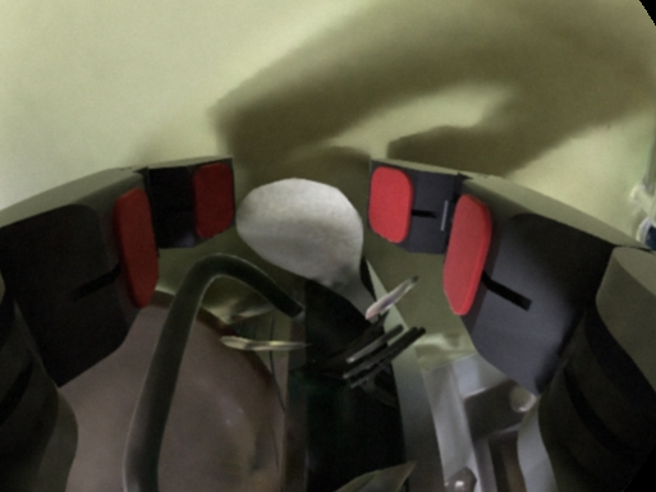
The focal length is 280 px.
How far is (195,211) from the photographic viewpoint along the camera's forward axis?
115mm

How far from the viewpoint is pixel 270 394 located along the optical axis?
0.21 meters

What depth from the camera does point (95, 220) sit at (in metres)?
0.05

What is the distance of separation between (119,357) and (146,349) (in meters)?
0.02

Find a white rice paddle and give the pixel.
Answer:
(304, 217)

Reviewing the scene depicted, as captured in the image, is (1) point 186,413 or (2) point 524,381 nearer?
(2) point 524,381

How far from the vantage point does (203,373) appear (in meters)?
0.18

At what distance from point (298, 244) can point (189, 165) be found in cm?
8.3

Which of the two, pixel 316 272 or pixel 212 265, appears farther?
pixel 316 272

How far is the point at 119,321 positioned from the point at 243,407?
0.17 meters

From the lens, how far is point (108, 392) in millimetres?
113

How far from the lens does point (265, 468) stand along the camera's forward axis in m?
0.17

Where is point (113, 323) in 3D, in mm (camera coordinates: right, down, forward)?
(-55, 21, 56)

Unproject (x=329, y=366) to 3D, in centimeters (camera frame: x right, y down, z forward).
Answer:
(0.2, 6.4, 14.2)

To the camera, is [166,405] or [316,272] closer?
[166,405]

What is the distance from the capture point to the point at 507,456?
0.38 m

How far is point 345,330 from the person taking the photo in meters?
0.25

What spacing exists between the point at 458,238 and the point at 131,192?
99 millimetres
